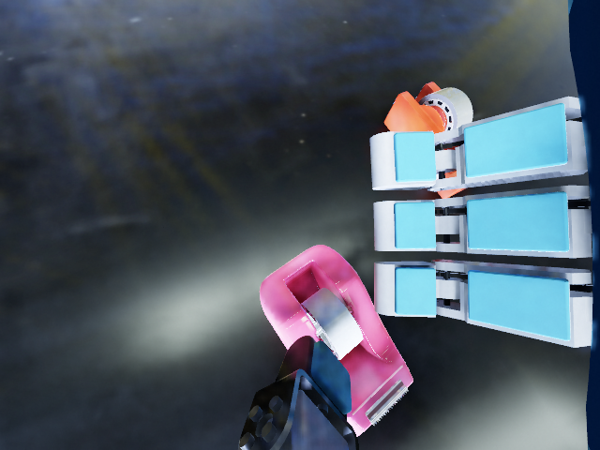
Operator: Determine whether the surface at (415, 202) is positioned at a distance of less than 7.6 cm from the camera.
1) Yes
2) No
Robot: 2
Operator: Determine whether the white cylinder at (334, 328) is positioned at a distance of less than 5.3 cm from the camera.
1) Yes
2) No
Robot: 2
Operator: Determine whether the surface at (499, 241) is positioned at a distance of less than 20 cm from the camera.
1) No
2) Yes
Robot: 2
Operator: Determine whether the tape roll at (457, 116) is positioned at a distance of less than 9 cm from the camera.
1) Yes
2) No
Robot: 2
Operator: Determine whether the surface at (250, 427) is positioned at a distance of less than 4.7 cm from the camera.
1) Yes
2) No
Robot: 2
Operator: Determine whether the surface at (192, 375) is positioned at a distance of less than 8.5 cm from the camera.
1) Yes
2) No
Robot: 2
